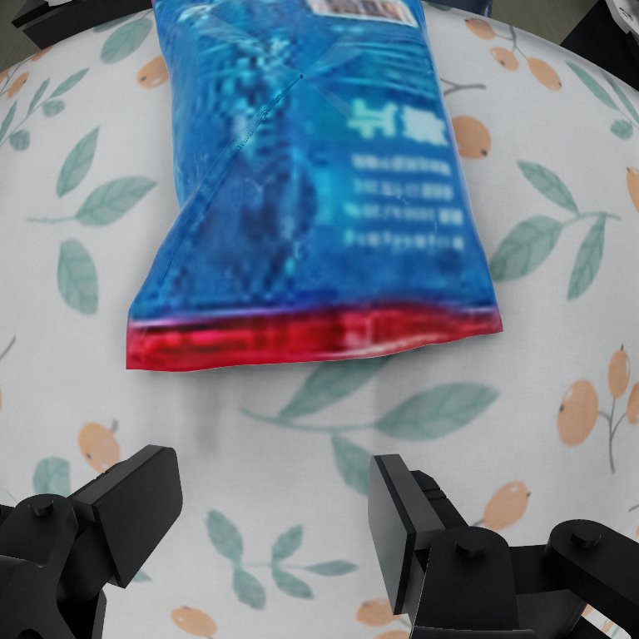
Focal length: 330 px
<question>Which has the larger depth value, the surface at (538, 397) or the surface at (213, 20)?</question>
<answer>the surface at (538, 397)</answer>
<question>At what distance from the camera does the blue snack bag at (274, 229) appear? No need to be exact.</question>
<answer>0.08 m</answer>
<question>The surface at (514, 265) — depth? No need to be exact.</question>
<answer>0.11 m</answer>
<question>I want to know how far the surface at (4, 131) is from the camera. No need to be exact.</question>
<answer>0.11 m</answer>
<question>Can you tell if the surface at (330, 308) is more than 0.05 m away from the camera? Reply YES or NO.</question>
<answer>YES</answer>
